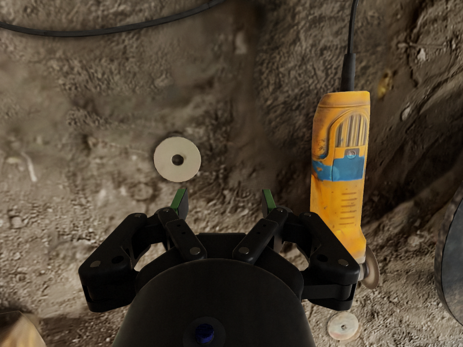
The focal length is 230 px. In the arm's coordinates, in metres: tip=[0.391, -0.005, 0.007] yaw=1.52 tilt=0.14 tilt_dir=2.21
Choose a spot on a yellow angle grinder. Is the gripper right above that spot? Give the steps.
Yellow angle grinder: at (342, 145)
Where the gripper would land: (218, 169)
Gap right in the picture ≈ 0.137 m
Gap up in the picture ≈ 0.040 m
Picture right, in the arm's axes = (cos(yaw), sin(yaw)) = (cos(1.52), sin(1.52)) = (0.051, 0.999)
Picture up, in the arm's axes = (-sin(yaw), cos(yaw)) = (-0.999, 0.051)
Move = gap right × picture right + gap up × picture up = 0.137 × (0.051, 0.999) + 0.040 × (-0.999, 0.051) = (-0.033, 0.139) m
Goal = tip + move = (0.391, -0.005) + (-0.033, 0.139) = (0.358, 0.134) m
Length of the move = √((-0.033)² + 0.139²) = 0.143 m
Lined up (within 0.02 m)? 0.143 ≥ 0.02, so no
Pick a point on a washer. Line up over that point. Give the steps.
Washer: at (163, 161)
Where the gripper would land: (218, 169)
Gap right in the picture ≈ -0.072 m
Gap up in the picture ≈ 0.015 m
Picture right, in the arm's axes = (cos(yaw), sin(yaw)) = (cos(1.52), sin(1.52)) = (0.051, 0.999)
Picture up, in the arm's axes = (-sin(yaw), cos(yaw)) = (-0.999, 0.051)
Move = gap right × picture right + gap up × picture up = -0.072 × (0.051, 0.999) + 0.015 × (-0.999, 0.051) = (-0.019, -0.071) m
Goal = tip + move = (0.391, -0.005) + (-0.019, -0.071) = (0.372, -0.076) m
Length of the move = √((-0.019)² + (-0.071)²) = 0.073 m
Already lined up (within 0.02 m)? 0.073 ≥ 0.02, so no
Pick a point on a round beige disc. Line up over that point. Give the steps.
Round beige disc: at (343, 334)
Where the gripper would land: (218, 169)
Gap right in the picture ≈ 0.217 m
Gap up in the picture ≈ -0.306 m
Picture right, in the arm's axes = (cos(yaw), sin(yaw)) = (cos(1.52), sin(1.52)) = (0.051, 0.999)
Picture up, in the arm's axes = (-sin(yaw), cos(yaw)) = (-0.999, 0.051)
Move = gap right × picture right + gap up × picture up = 0.217 × (0.051, 0.999) + (-0.306) × (-0.999, 0.051) = (0.317, 0.201) m
Goal = tip + move = (0.391, -0.005) + (0.317, 0.201) = (0.708, 0.196) m
Length of the move = √(0.317² + 0.201²) = 0.375 m
Already lined up (within 0.02 m)? 0.375 ≥ 0.02, so no
